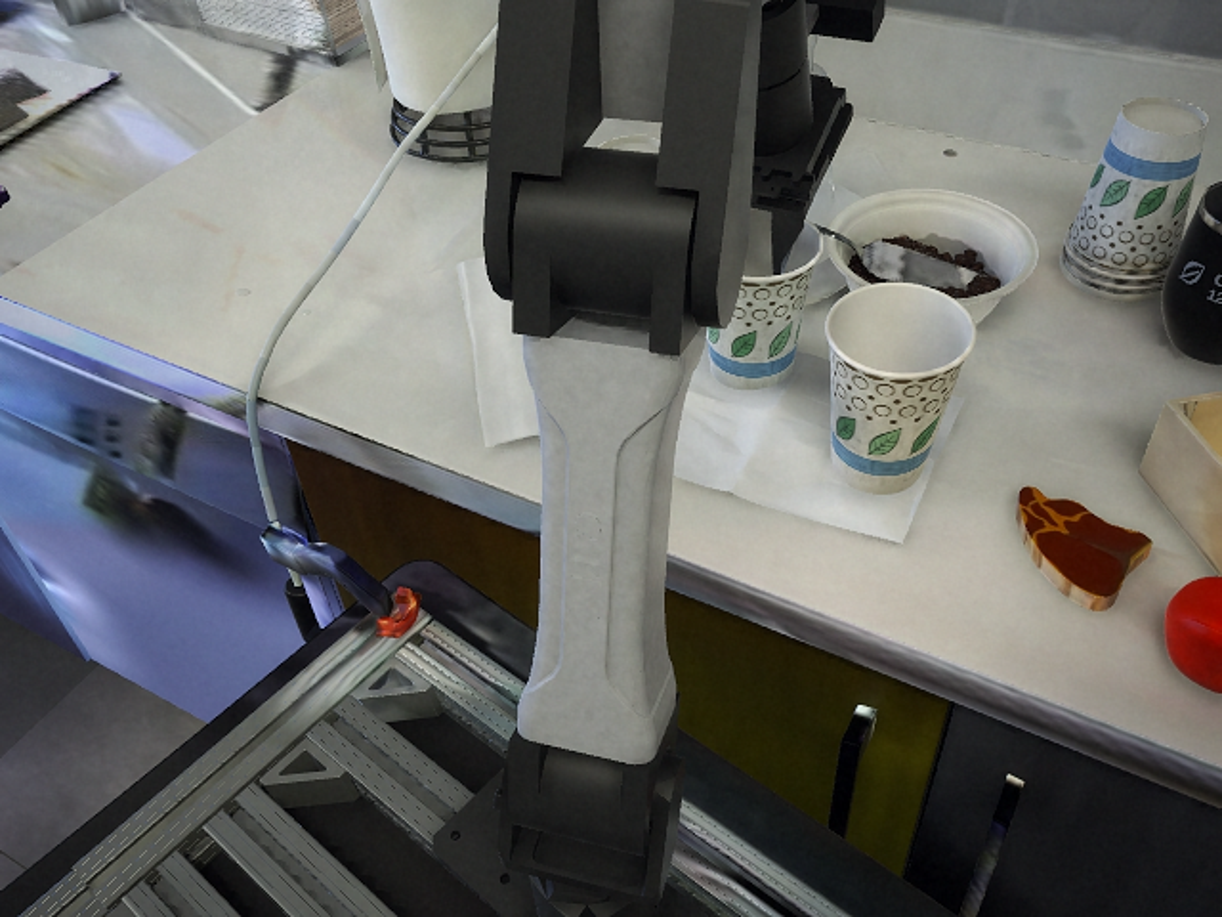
I need the width of the toy steak at (1085, 539). Report lengths in centimeters.
=> 7.0 cm
Which one is closer up, the toy steak at (1085, 539) or the metal serving utensil at (932, 272)?
=> the toy steak
